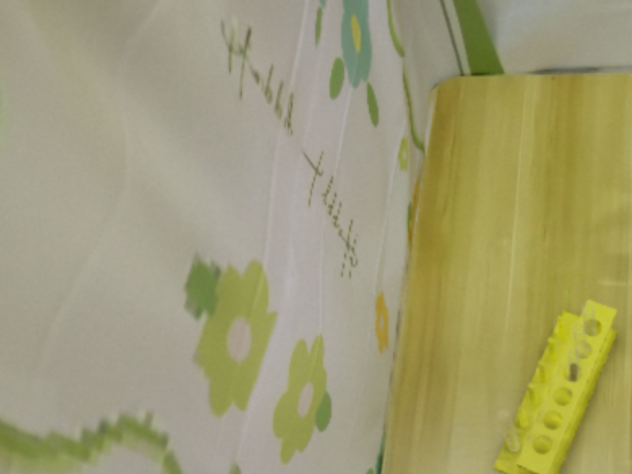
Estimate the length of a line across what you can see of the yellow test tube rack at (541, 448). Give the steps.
True size ≈ 7.9 cm
Opposite edges: (531, 380), (587, 403)
Apparent size = √((587 - 531)² + (403 - 380)²) = 61 px
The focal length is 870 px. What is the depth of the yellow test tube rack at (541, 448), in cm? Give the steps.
Depth = focal length · true size / apparent size = 870 · 7.9 / 61 = 112.7 cm
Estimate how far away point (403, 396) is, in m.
1.179
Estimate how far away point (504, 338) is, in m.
1.185
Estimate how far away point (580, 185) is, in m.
1.258
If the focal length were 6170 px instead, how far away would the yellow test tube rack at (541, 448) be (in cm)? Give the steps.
Depth = focal length · true size / apparent size = 6170 · 7.9 / 61 = 799.1 cm
